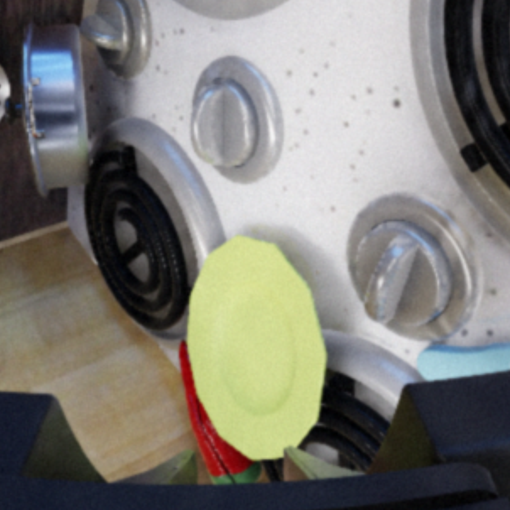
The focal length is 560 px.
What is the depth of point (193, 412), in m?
0.275
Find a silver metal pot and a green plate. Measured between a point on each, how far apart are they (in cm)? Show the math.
Silver metal pot: at (51, 119), depth ≈ 24.8 cm
Green plate: at (252, 326), depth ≈ 24.0 cm
Gap in the image plane ≈ 13.2 cm
Depth gap = 24.8 − 24.0 = 0.8 cm
Straight-line distance = √(gap in the image plane² + depth gap²) = √(13.2² + 0.8²) = 13.2 cm
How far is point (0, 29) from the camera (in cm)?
28.8
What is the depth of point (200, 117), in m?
0.217
